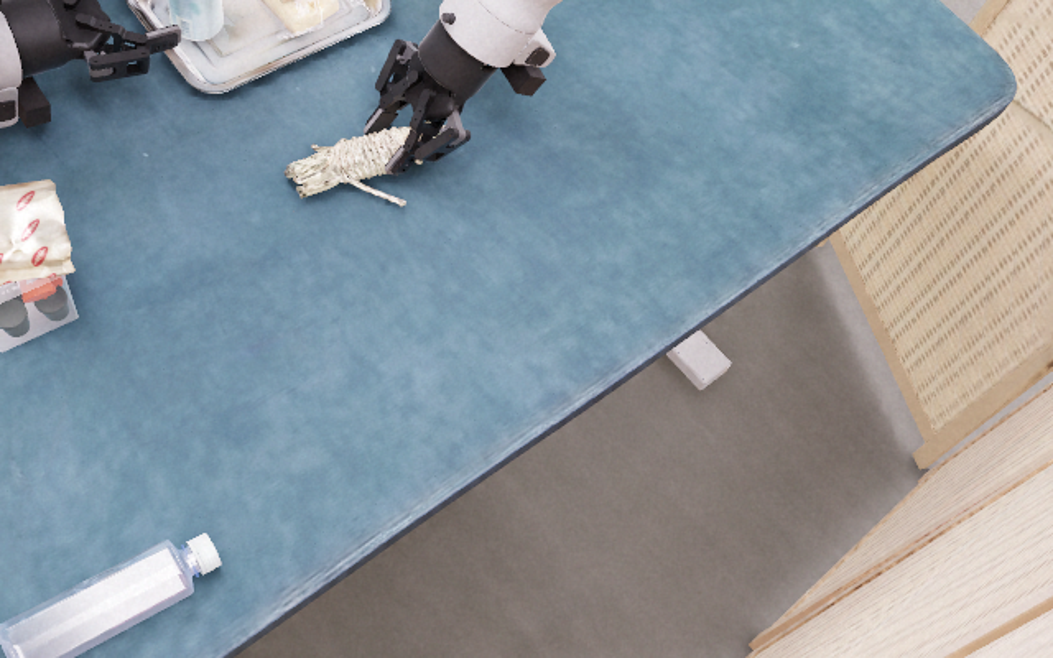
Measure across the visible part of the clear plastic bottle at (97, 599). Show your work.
True size ≈ 5.1 cm
Endpoints: (87, 580), (115, 634)
Size in pixels = √((115 − 87)² + (634 − 580)²) = 61 px
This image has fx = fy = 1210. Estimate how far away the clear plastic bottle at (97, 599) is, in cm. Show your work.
Distance = focal length × true size / size in pixels = 1210 × 5.1 / 61 = 101.2 cm
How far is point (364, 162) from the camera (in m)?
1.26
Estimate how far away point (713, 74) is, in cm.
143.8
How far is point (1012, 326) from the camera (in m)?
1.80
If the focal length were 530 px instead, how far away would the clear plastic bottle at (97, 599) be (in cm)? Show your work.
Distance = focal length × true size / size in pixels = 530 × 5.1 / 61 = 44.3 cm
